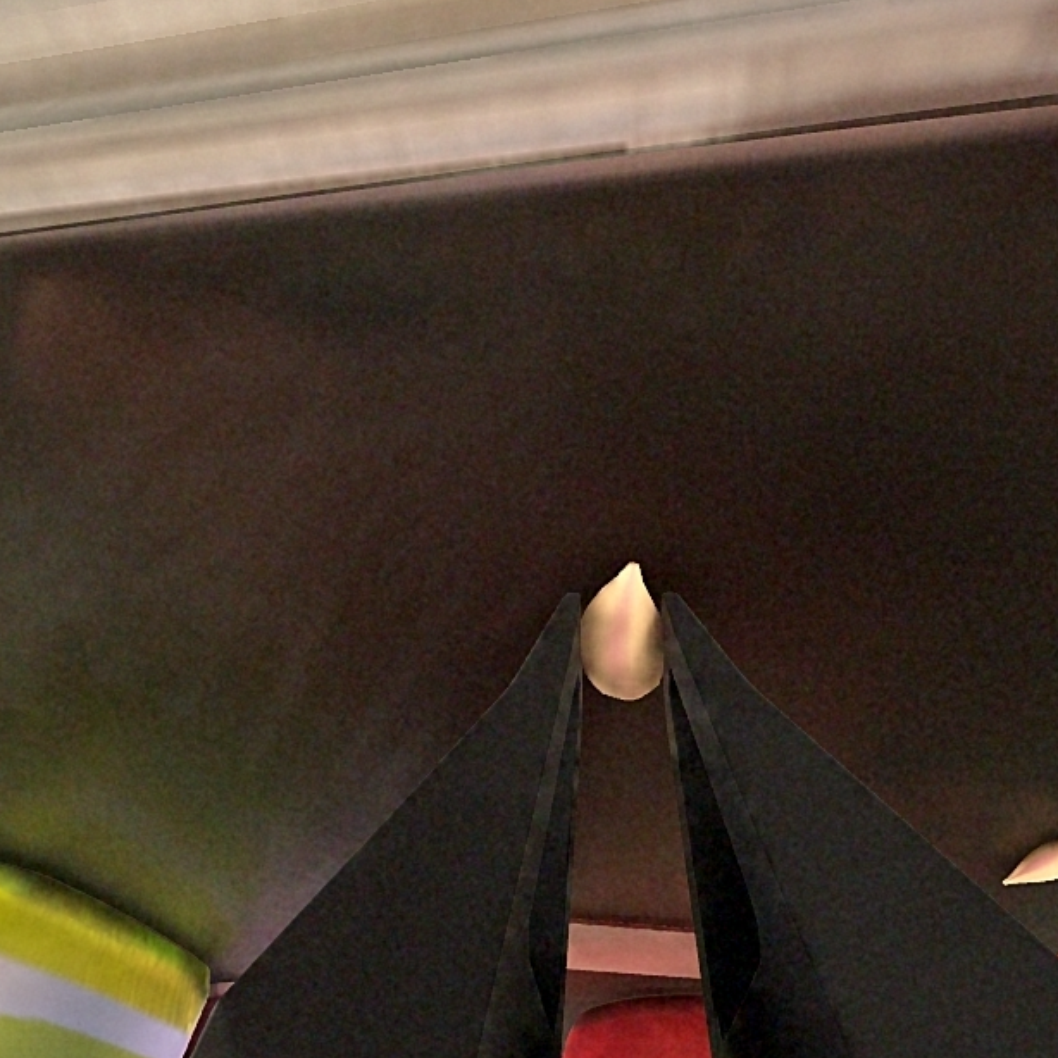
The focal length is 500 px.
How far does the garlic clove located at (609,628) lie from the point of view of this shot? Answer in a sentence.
Its depth is about 97 mm.
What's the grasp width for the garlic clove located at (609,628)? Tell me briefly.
Maybe 16 mm.
